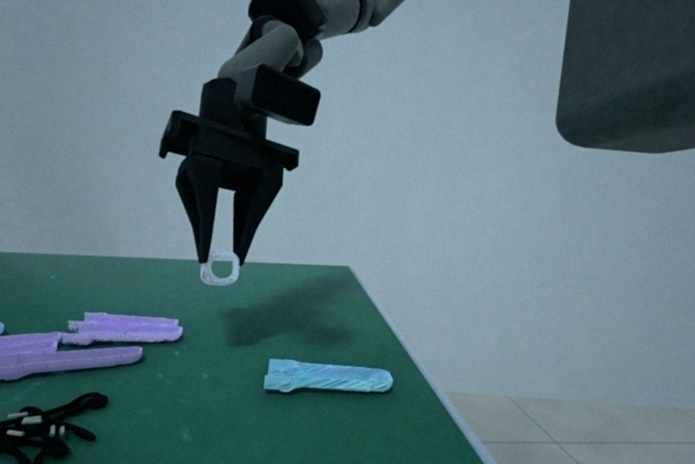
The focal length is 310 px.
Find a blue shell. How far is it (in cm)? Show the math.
Location: (344, 377)
Edges: (267, 373), (390, 386)
Apparent size = sqrt((390 - 267)^2 + (386 - 373)^2) = 124 px
Physical size: about 8.9 cm
Distance = focal length * physical size / apparent size = 310 * 8.9 / 124 = 22.2 cm
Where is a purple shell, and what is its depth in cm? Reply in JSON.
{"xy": [100, 358], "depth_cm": 23.0}
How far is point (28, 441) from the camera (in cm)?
15.8
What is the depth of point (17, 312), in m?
0.34
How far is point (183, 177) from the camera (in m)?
0.26
